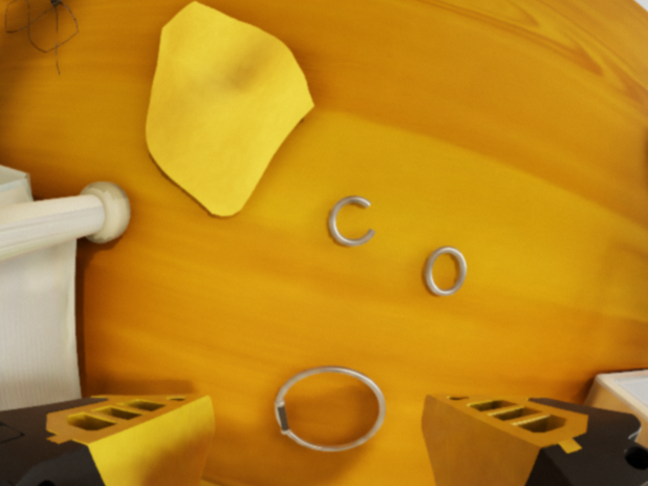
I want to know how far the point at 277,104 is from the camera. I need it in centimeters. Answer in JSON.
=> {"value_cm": 11.4}
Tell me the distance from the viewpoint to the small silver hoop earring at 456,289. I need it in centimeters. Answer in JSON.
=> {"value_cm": 13.1}
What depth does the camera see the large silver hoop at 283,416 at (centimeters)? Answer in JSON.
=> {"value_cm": 14.1}
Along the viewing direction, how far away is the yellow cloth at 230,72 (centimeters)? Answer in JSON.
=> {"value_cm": 11.8}
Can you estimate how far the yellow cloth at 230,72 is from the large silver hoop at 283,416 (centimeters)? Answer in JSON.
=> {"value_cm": 15.0}
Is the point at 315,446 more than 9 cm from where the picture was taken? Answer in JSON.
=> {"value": true}
